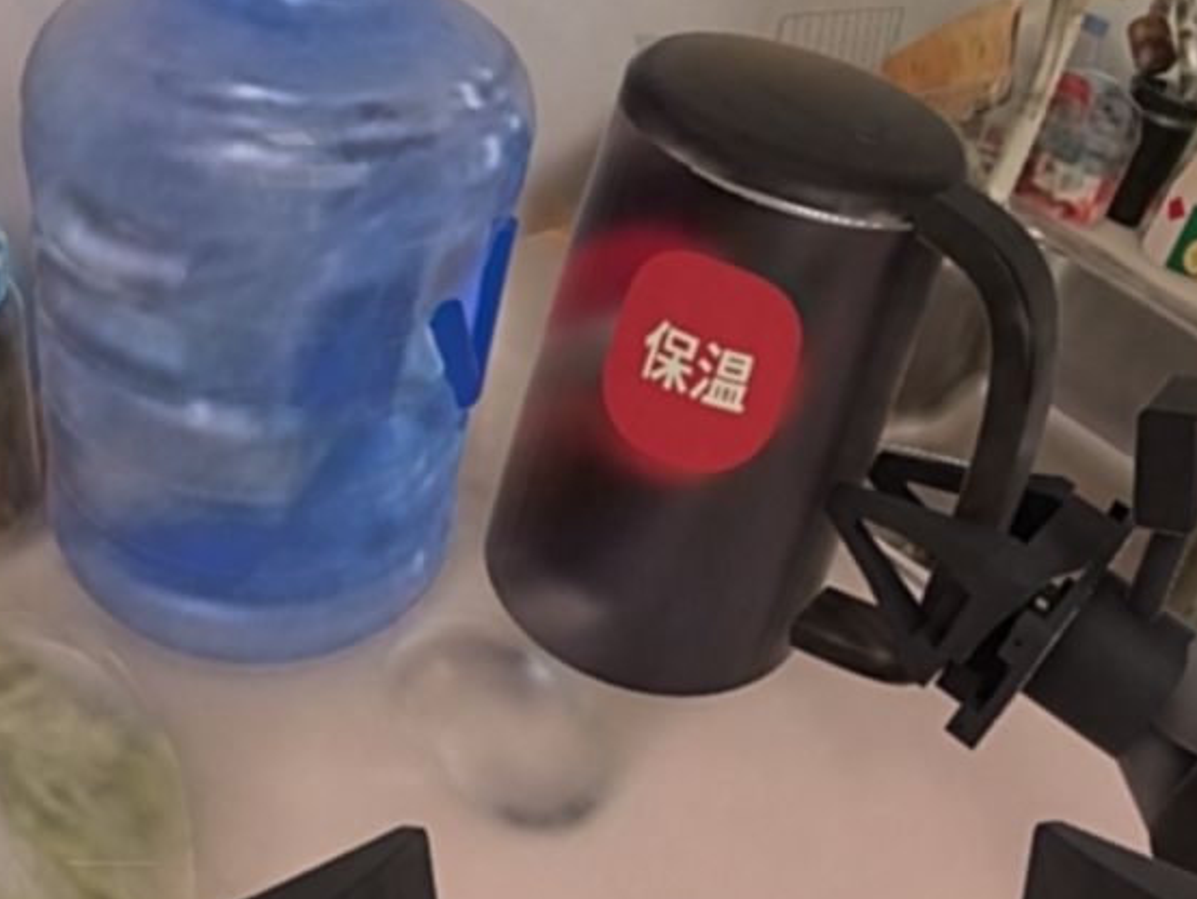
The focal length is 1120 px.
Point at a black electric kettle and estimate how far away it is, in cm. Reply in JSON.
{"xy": [644, 519], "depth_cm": 41.3}
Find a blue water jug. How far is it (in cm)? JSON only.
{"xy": [217, 487], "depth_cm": 34.9}
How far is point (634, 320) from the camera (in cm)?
38.5
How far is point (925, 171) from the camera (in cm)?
36.6
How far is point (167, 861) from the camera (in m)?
0.31
